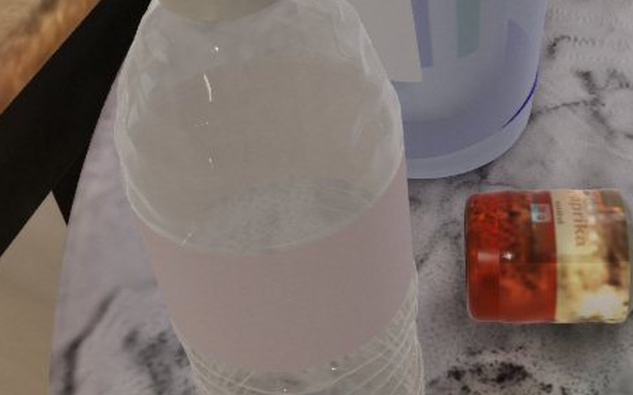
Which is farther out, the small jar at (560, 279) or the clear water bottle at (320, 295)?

the small jar

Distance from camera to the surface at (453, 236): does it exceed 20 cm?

yes

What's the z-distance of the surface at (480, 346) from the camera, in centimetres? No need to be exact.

36 cm

